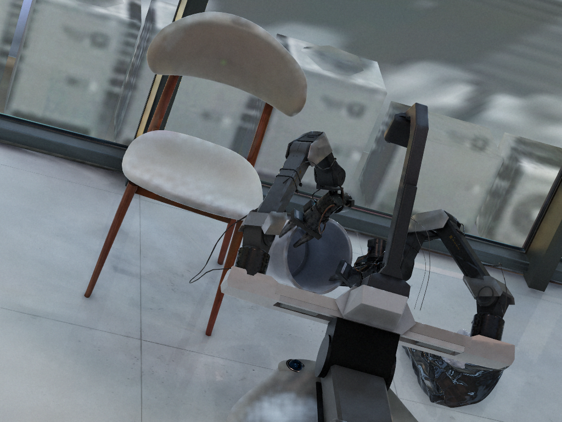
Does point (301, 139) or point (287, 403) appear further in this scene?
point (301, 139)

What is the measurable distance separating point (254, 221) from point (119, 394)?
61.7cm

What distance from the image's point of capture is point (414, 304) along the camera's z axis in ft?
16.579

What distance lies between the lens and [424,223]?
4280 millimetres

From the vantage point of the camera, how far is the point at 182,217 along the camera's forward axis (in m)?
5.029

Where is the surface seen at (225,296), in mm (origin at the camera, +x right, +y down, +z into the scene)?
(-172, 264, 4703)

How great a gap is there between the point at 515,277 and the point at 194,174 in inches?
63.17

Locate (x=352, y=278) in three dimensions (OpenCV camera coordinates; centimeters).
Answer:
(20.6, 19.5, 440.8)

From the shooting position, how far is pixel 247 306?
15.403 feet

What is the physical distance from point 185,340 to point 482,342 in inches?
35.99

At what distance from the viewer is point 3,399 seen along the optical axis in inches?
154.45

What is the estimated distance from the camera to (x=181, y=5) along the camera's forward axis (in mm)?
4858

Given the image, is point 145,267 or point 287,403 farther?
point 145,267

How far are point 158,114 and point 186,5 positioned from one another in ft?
1.305

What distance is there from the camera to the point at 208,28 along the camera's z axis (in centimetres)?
442.7

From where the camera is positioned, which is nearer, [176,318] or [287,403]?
[287,403]

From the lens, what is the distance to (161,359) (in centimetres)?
430.7
